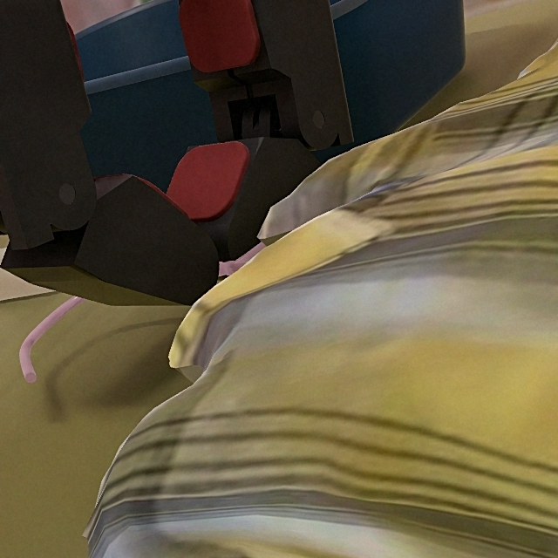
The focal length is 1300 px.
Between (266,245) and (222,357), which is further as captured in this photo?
(266,245)

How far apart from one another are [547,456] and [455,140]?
176 mm

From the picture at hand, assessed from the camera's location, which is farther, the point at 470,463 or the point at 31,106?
the point at 31,106

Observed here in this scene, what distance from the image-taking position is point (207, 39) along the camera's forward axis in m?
0.448

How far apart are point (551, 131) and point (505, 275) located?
92 millimetres

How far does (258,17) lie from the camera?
43.3 centimetres

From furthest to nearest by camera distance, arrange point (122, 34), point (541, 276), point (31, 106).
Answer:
point (122, 34), point (31, 106), point (541, 276)

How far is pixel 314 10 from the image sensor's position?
45.0cm

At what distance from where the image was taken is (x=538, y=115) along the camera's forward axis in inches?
14.97

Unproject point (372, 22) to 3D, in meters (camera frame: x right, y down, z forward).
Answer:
(0.038, -0.104, 0.526)

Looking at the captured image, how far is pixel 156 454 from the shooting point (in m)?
0.262

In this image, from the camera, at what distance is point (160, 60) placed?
737mm

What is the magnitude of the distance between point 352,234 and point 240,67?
122mm

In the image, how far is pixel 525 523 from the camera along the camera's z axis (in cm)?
20.7

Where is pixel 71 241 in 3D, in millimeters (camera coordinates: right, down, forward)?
(-61, -11, 382)

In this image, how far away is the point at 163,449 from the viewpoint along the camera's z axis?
0.263 metres

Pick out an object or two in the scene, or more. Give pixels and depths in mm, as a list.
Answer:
- pink hanger [24, 349]: 431 mm

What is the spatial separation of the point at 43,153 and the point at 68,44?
0.033 metres
